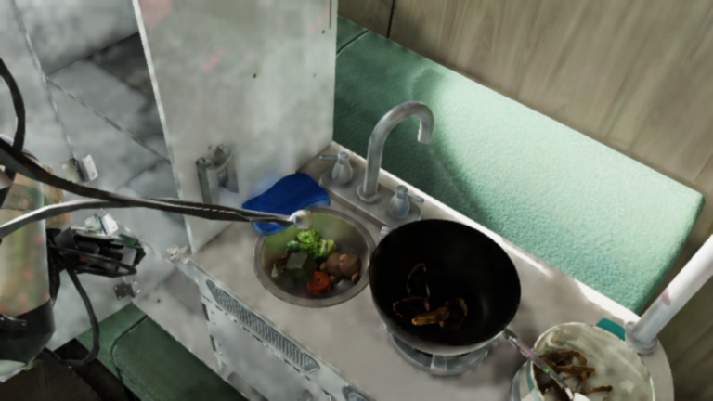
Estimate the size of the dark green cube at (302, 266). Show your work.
Actual size ~ 4.7 cm
Edges: (284, 269), (317, 265)
Size in the image = sqrt((317 - 284)**2 + (269 - 265)**2) = 33 px
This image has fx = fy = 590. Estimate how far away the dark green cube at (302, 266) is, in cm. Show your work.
Depth = focal length * actual size / size in the image = 590 * 4.7 / 33 = 84.0 cm
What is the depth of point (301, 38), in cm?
73.3
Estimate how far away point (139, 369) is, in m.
1.103
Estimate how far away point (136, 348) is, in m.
1.120
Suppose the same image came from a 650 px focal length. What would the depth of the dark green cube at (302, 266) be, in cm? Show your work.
Depth = focal length * actual size / size in the image = 650 * 4.7 / 33 = 92.6 cm
